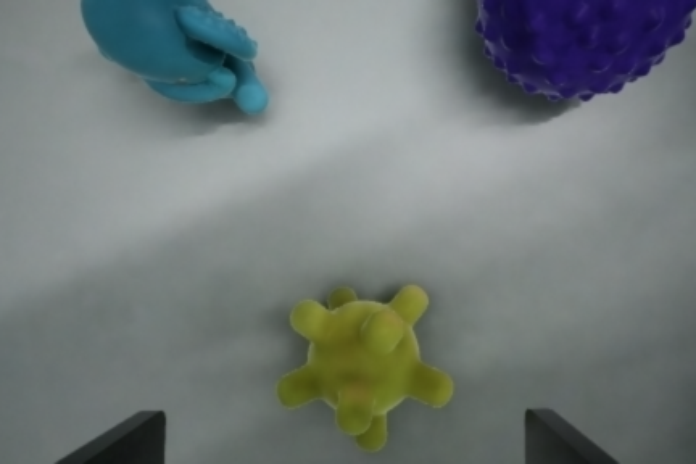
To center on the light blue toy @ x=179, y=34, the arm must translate left.
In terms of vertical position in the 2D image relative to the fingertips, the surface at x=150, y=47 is further up.
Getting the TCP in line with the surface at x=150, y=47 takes 2.6 in left and 4.5 in up.
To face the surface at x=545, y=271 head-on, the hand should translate 3.7 in right and 1.6 in up.
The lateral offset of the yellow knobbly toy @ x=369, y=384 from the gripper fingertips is 0.2 in right.
